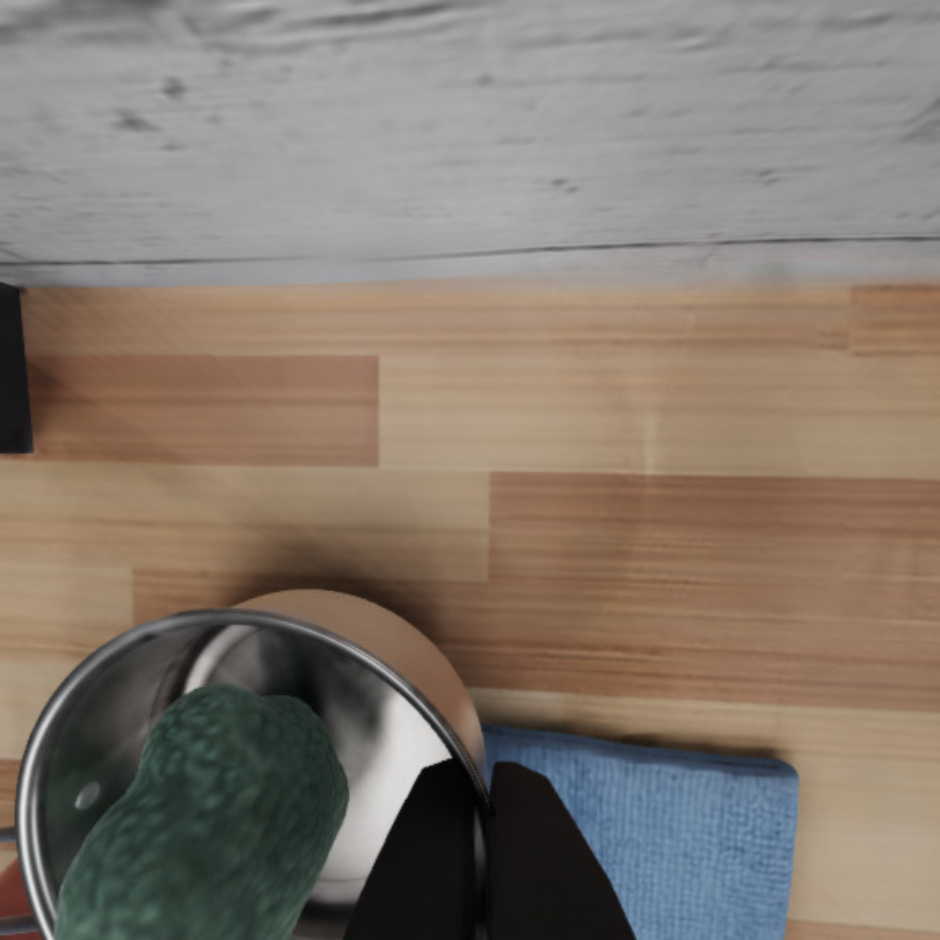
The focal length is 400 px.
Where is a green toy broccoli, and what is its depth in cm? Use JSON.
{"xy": [168, 865], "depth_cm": 6.1}
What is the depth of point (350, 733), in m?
0.102
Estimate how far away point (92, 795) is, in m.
0.088
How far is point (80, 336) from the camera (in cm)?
11.5
